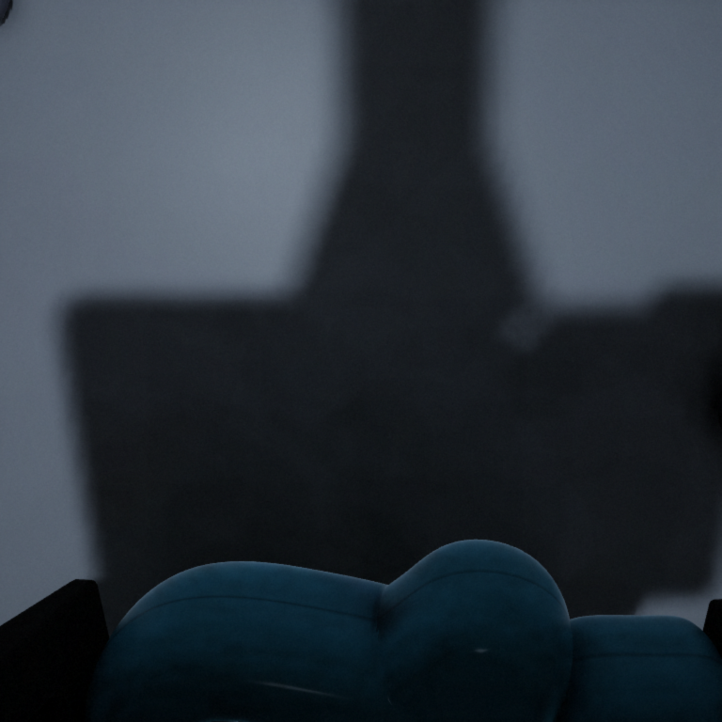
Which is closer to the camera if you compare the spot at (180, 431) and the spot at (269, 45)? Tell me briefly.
Looks like the spot at (269, 45).

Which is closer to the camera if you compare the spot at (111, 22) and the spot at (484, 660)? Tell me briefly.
Looks like the spot at (484, 660).

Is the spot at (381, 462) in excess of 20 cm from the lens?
nope

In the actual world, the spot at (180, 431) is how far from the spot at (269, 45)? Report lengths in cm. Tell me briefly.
I'd say 7.8 cm.

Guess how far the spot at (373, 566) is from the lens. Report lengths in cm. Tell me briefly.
17.5 cm or so.

